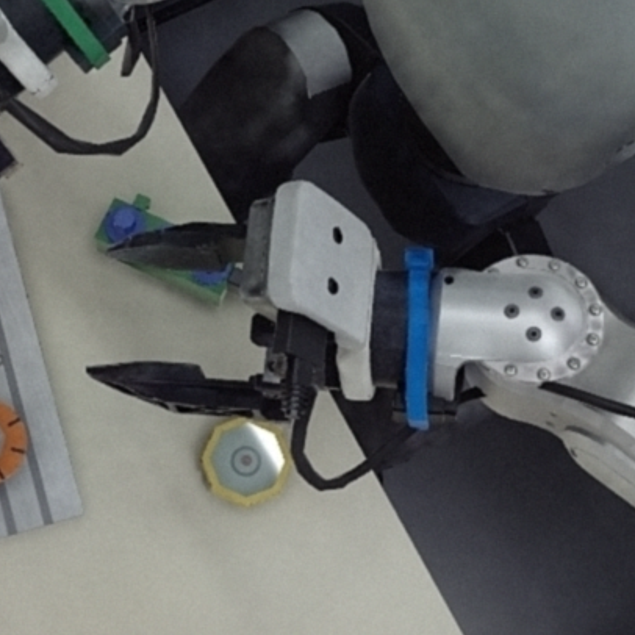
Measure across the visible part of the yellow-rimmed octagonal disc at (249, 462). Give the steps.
True size ≈ 4.7 cm
Edges: (206, 444), (286, 478)
Size in pixels = √((286 − 206)² + (478 − 444)²) = 87 px
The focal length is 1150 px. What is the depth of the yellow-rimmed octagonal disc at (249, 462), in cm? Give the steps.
Distance = focal length × true size / size in pixels = 1150 × 4.7 / 87 = 62.1 cm
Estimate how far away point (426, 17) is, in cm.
48.1
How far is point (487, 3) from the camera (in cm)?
43.3
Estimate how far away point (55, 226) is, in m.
0.670
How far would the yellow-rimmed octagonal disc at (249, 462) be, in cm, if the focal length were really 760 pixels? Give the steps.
Distance = focal length × true size / size in pixels = 760 × 4.7 / 87 = 41.1 cm
